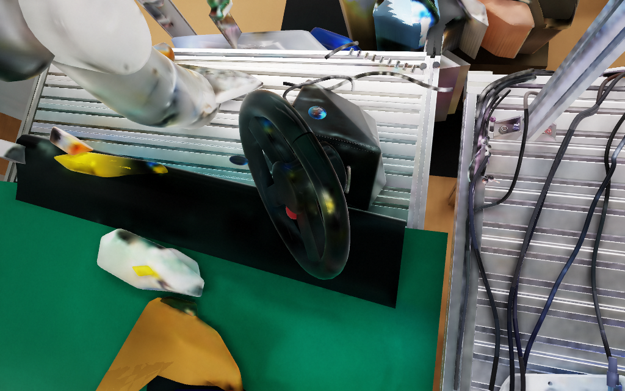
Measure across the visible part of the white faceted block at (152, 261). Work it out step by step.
Actual size ≈ 8.7 cm
Edge pixels: (141, 288), (160, 245)
Apparent size = sqrt((160 - 141)^2 + (288 - 245)^2) = 47 px
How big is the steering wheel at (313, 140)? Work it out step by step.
Actual size ≈ 25.7 cm
Edge pixels: (273, 224), (337, 94)
Apparent size = sqrt((337 - 273)^2 + (224 - 94)^2) = 145 px
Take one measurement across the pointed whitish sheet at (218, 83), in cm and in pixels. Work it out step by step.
Actual size ≈ 6.7 cm
Edge pixels: (216, 103), (220, 69)
Apparent size = sqrt((220 - 216)^2 + (103 - 69)^2) = 34 px
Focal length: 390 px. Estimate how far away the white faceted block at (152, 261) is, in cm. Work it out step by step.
Distance from the camera = focal length * actual size / apparent size = 390 * 8.7 / 47 = 72.2 cm
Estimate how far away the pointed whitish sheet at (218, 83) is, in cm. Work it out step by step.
Distance from the camera = focal length * actual size / apparent size = 390 * 6.7 / 34 = 76.9 cm
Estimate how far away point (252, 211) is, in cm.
71.1
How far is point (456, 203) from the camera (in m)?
0.656
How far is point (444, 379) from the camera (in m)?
0.584
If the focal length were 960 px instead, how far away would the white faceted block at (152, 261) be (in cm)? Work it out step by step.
Distance from the camera = focal length * actual size / apparent size = 960 * 8.7 / 47 = 177.7 cm
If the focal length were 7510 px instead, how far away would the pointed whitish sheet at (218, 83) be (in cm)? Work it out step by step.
Distance from the camera = focal length * actual size / apparent size = 7510 * 6.7 / 34 = 1479.9 cm
